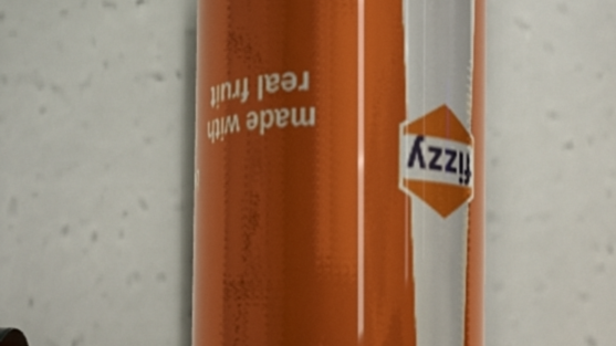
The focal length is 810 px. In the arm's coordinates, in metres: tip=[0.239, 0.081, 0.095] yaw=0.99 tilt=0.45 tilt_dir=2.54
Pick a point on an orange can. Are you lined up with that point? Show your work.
Orange can: pixel (290, 53)
Where the gripper would land: (379, 336)
Offset right in the picture ≈ -0.015 m
Offset up in the picture ≈ 0.048 m
Picture right, in the arm's axes = (cos(yaw), sin(yaw)) = (cos(0.99), sin(0.99)) = (0.549, 0.836)
Picture up, in the arm's axes = (-sin(yaw), cos(yaw)) = (-0.836, 0.549)
Move = offset right * picture right + offset up * picture up = -0.015 * (0.549, 0.836) + 0.048 * (-0.836, 0.549) = (-0.048, 0.014) m
Target = tip + move = (0.239, 0.081) + (-0.048, 0.014) = (0.191, 0.095) m
Length of the move = sqrt((-0.048)^2 + 0.014^2) = 0.050 m
Lined up (within 0.02 m)? 0.050 >= 0.02, so no
